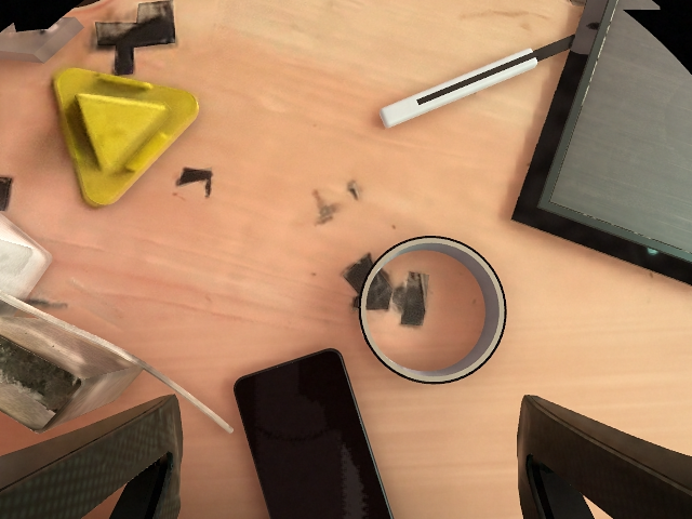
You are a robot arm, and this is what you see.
Prompt: What's the depth of the yellow triangular block at (100, 117) in this frame?
Response: 308mm

Prompt: Could you tell me how far apart the phone at (315, 425) and the yellow triangular block at (100, 117) really are?
Response: 233mm

Prompt: Camera-to-phone at (315, 425) range?
Response: 296mm

